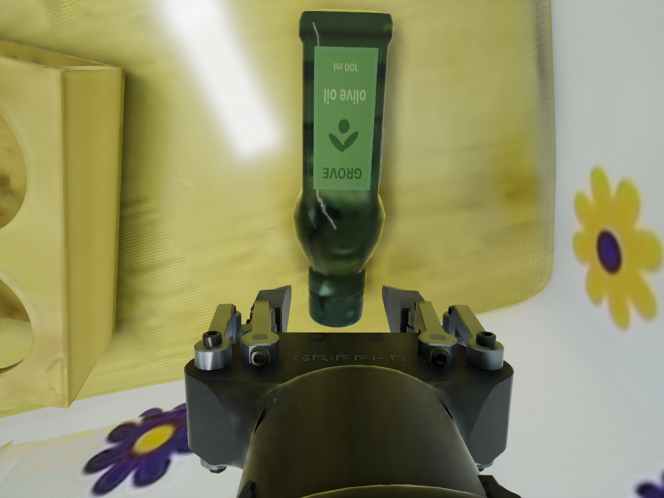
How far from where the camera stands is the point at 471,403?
0.354 feet

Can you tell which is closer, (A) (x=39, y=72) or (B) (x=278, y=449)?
(B) (x=278, y=449)

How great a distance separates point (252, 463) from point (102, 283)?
0.194 m

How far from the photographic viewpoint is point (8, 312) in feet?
0.856

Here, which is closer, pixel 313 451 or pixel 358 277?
pixel 313 451

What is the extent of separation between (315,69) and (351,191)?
0.176 ft

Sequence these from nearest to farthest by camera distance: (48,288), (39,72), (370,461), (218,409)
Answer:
(370,461) < (218,409) < (39,72) < (48,288)

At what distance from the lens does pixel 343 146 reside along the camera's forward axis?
0.188 metres

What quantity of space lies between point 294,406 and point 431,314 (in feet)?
0.245

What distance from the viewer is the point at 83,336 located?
0.222 m

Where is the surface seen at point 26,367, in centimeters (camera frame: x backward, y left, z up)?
(-20.8, 14.8, -5.8)

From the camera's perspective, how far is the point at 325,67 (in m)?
0.176

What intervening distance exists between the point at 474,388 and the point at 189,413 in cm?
7.7

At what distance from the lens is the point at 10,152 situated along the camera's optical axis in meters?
0.220

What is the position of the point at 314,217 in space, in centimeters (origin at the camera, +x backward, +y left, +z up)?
(-19.8, 0.8, 1.5)

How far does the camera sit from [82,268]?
0.204 meters

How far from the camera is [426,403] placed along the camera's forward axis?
0.086 metres
